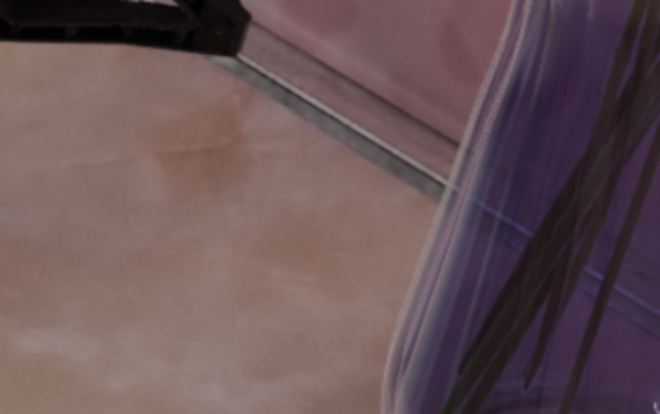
point column 166, row 247 camera depth - 136 cm
point column 292, row 392 distance from viewpoint - 131 cm
farther object (point column 375, row 12 | point column 19, row 4) - point column 375, row 12
point column 243, row 354 z-depth - 132 cm
camera depth of point column 369, row 309 - 134 cm
